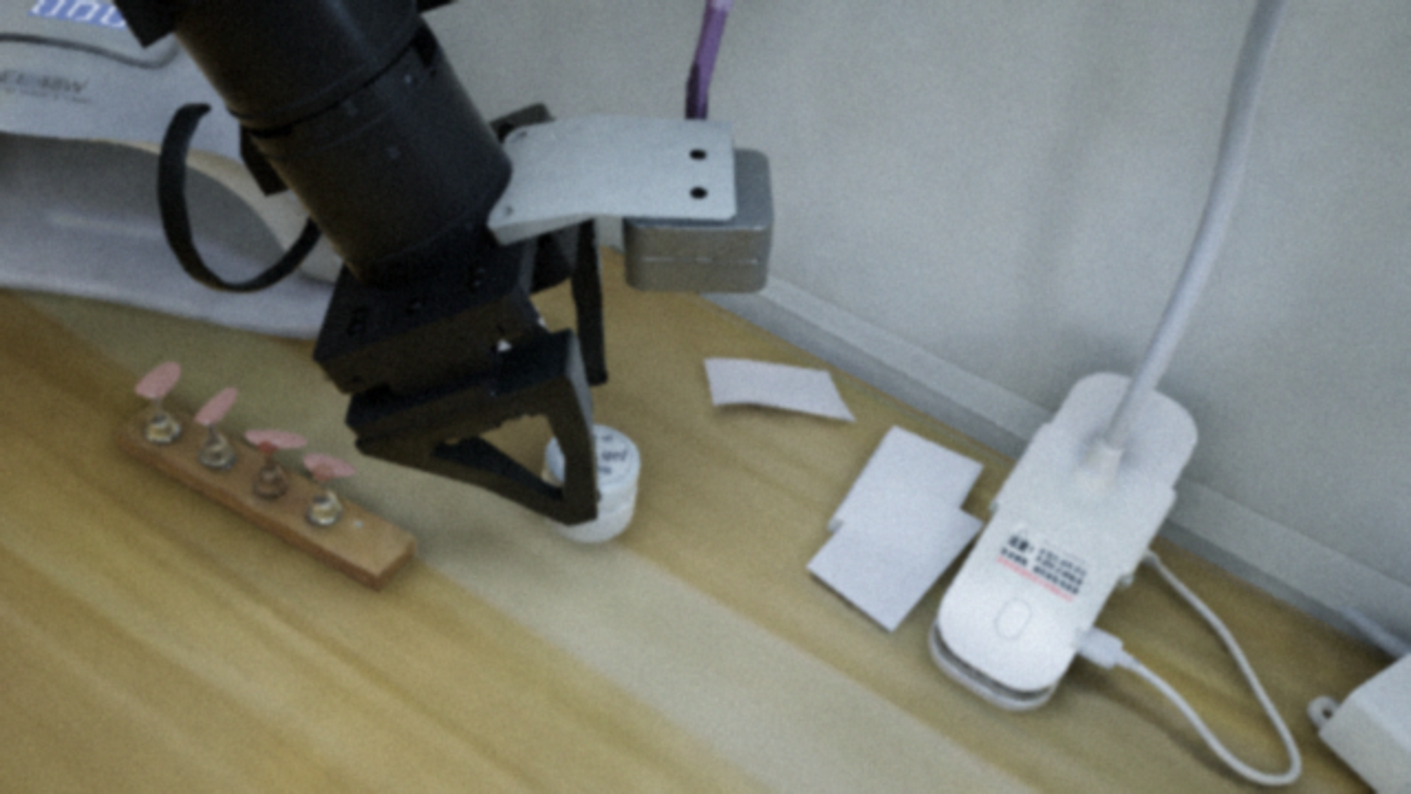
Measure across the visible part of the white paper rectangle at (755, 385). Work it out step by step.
Real size: about 5.5 cm
Endpoints: (710, 380), (839, 395)
Size in the image = sqrt((839 - 710)^2 + (395 - 380)^2) = 130 px
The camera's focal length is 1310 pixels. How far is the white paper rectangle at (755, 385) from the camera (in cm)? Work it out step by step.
Distance from the camera = focal length * real size / size in the image = 1310 * 5.5 / 130 = 55.4 cm
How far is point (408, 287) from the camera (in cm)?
37.0
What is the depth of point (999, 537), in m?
0.455
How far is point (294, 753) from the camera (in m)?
0.392
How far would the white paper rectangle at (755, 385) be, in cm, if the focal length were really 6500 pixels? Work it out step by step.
Distance from the camera = focal length * real size / size in the image = 6500 * 5.5 / 130 = 275.0 cm
